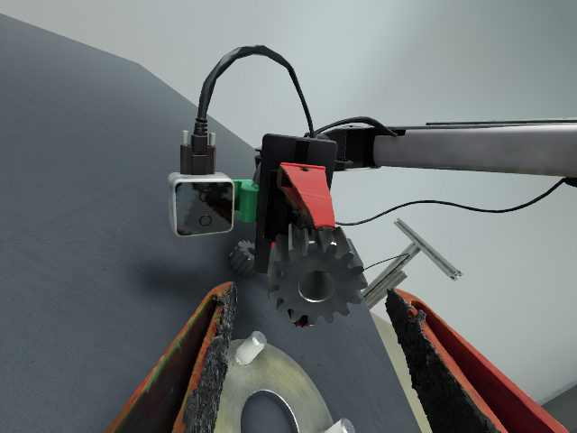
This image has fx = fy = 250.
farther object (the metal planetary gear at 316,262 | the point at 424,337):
metal planetary gear at 316,262
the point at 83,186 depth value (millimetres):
261
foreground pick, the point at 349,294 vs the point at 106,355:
point at 349,294
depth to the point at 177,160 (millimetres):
466
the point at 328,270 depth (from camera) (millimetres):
102
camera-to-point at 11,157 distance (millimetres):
232
